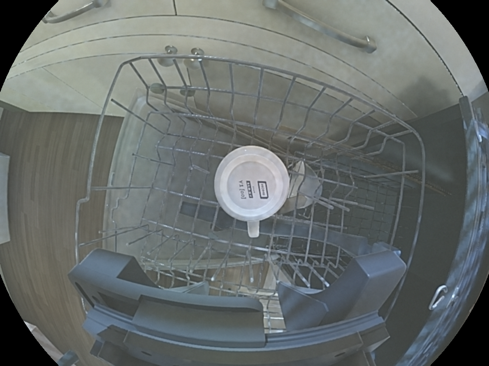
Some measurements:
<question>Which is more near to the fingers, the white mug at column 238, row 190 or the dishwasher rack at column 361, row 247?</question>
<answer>white mug</answer>
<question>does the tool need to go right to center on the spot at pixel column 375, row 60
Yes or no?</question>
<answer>Yes</answer>
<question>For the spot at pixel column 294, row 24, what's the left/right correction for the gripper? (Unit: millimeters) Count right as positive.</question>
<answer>62</answer>
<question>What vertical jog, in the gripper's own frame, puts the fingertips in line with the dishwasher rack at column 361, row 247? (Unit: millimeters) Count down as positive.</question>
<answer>42</answer>
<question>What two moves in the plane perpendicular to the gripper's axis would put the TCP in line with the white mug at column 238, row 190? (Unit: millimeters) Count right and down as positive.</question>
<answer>[-6, -60]</answer>
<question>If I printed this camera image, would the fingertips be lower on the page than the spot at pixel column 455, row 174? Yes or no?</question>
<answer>Yes</answer>
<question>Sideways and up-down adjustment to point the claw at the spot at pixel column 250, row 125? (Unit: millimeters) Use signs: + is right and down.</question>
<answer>[10, -131]</answer>
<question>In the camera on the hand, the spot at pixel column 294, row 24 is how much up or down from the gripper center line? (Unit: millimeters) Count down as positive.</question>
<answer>-266</answer>
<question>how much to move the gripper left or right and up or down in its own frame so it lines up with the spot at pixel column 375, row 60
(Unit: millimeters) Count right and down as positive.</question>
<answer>[182, -241]</answer>
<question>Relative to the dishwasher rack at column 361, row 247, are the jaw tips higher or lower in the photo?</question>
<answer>Lower</answer>
